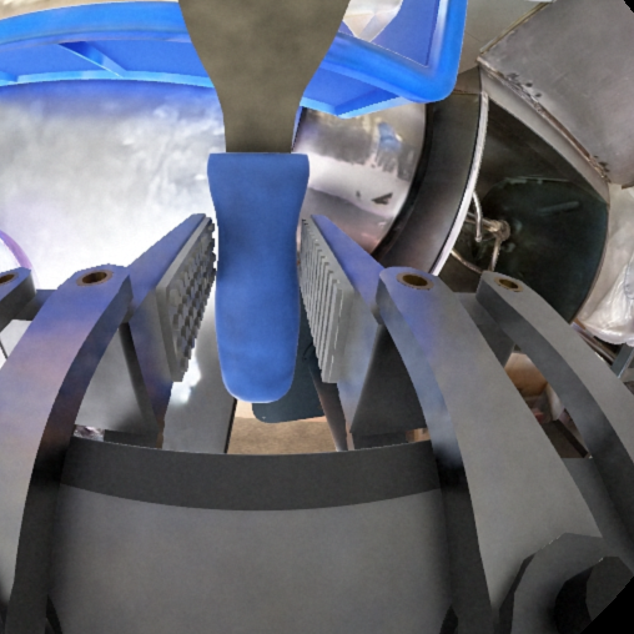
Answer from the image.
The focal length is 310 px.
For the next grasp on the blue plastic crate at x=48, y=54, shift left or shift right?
left
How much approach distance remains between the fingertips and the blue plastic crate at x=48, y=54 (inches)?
4.1
